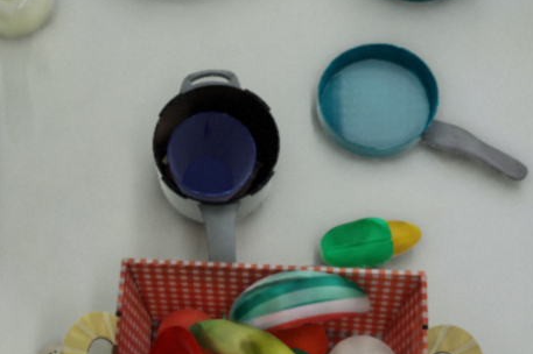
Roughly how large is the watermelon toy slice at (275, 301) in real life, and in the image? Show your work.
Physical span: about 11.0 cm
Endpoints: (229, 311), (359, 285)
Span in the image = sqrt((359 - 229)^2 + (311 - 285)^2) = 133 px
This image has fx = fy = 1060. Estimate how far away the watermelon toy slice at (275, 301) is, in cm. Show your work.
Distance = focal length * physical span / span in the image = 1060 * 11.0 / 133 = 87.7 cm
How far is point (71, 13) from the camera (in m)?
1.113
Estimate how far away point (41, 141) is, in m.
1.068
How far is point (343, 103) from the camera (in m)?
1.036
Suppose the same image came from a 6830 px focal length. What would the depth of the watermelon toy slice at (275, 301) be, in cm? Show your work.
Distance = focal length * physical span / span in the image = 6830 * 11.0 / 133 = 564.9 cm
